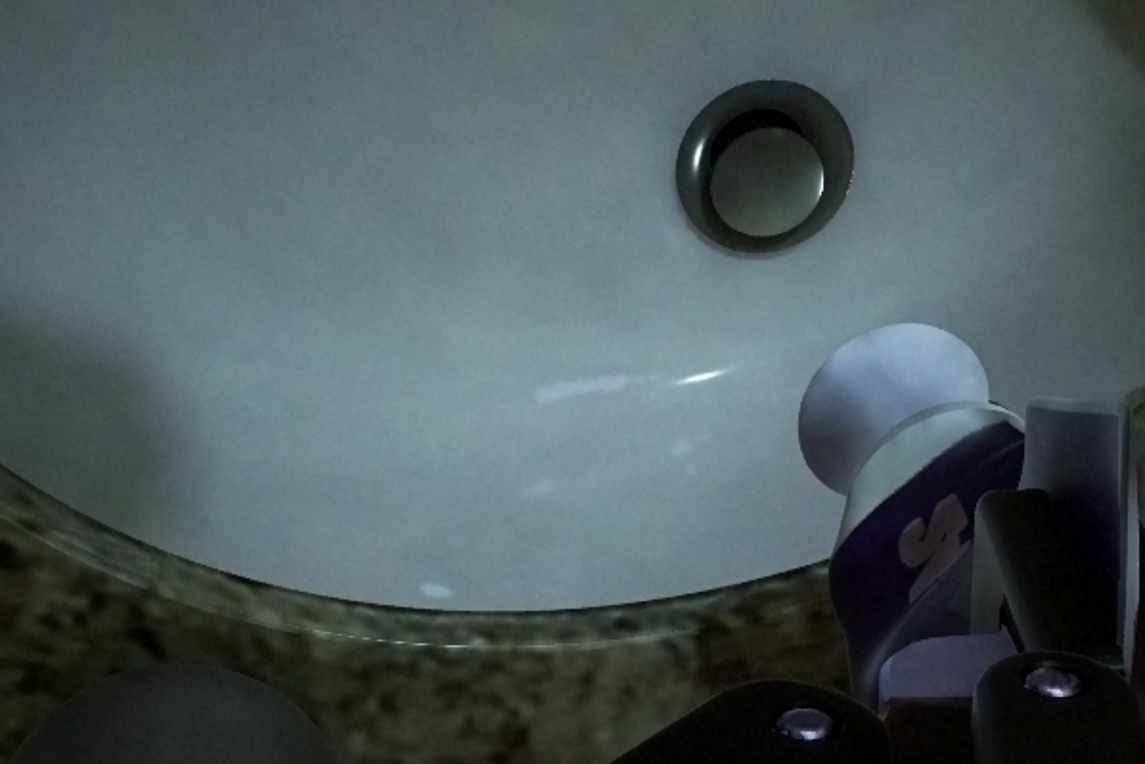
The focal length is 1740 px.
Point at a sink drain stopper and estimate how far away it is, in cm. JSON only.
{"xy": [764, 179], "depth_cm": 55.3}
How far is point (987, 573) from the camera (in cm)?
16.2
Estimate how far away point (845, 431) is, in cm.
25.7
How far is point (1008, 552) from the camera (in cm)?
15.5
